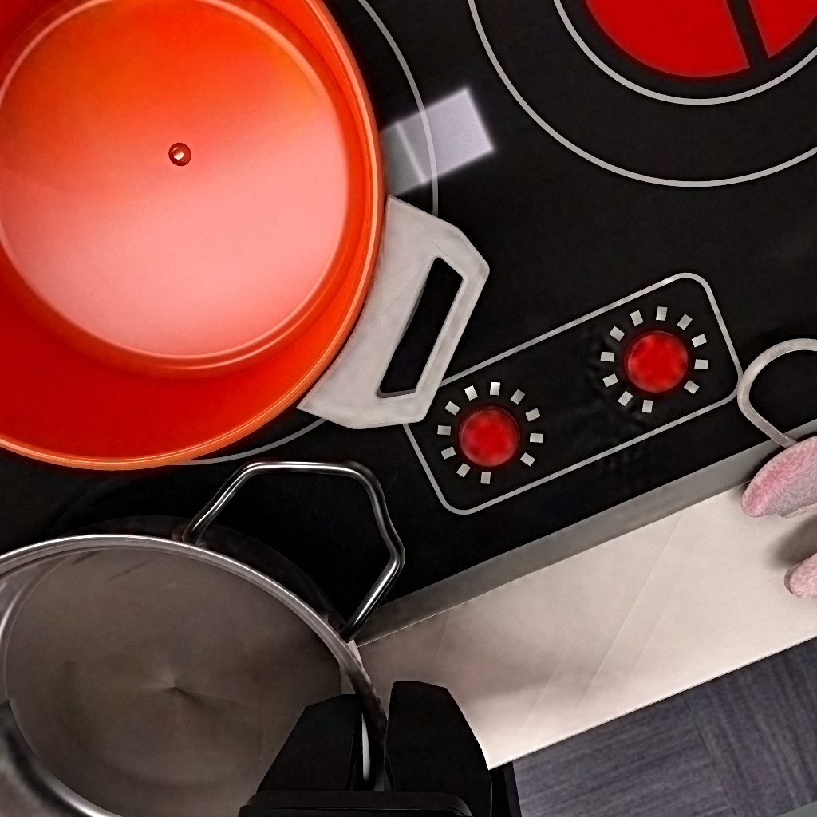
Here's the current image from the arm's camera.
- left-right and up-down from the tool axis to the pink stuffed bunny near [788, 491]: right: 0.083m / up: 0.049m
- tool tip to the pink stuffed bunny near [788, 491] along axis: 0.010m
